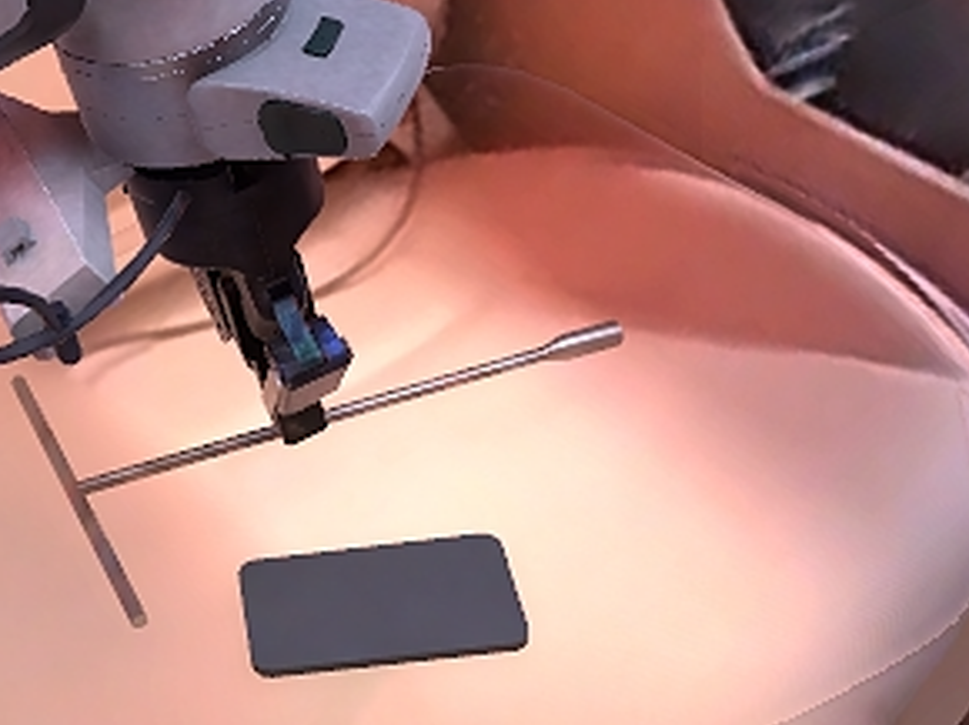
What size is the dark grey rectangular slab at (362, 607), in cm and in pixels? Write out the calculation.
Physical size ≈ 12.1 cm
Opposite edges: (244, 620), (517, 590)
Size in pixels = sqrt((517 - 244)^2 + (620 - 590)^2) = 275 px
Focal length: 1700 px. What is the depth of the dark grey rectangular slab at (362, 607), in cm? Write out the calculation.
Distance = focal length * physical size / size in pixels = 1700 * 12.1 / 275 = 74.8 cm
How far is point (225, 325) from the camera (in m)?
0.72
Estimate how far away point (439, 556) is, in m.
0.76
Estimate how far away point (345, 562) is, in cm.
76.3
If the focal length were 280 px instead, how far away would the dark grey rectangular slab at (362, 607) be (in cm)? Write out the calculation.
Distance = focal length * physical size / size in pixels = 280 * 12.1 / 275 = 12.3 cm
